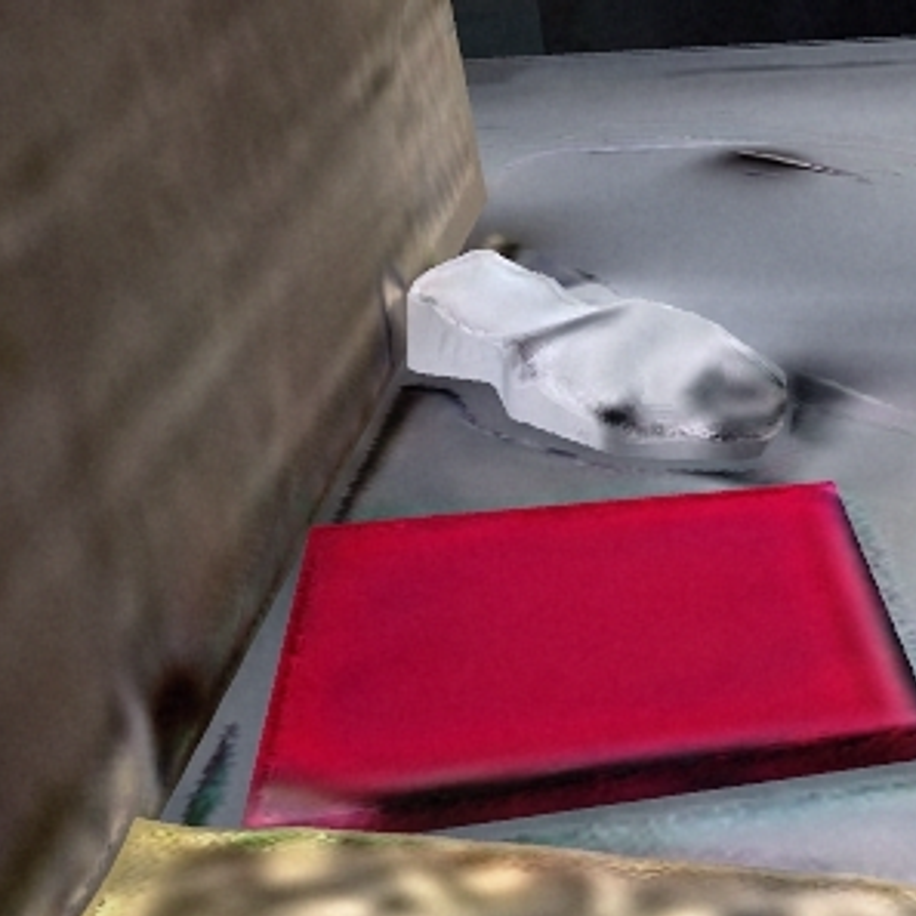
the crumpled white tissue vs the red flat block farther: crumpled white tissue
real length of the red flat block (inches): 4
